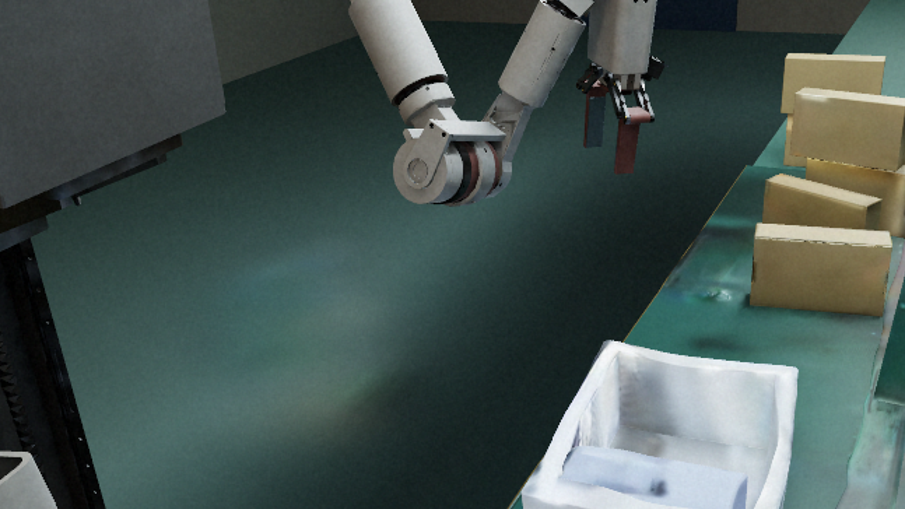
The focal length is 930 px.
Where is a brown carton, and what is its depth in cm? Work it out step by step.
Location: (828, 118)
Endpoints: (846, 163), (854, 92)
Span in pixels = sqrt((854 - 846)^2 + (163 - 92)^2) = 71 px
Physical span: about 11.4 cm
Distance = focal length * physical span / span in pixels = 930 * 11.4 / 71 = 149.3 cm
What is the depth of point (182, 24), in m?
0.848
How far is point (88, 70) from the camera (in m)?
0.758
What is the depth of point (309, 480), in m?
2.240
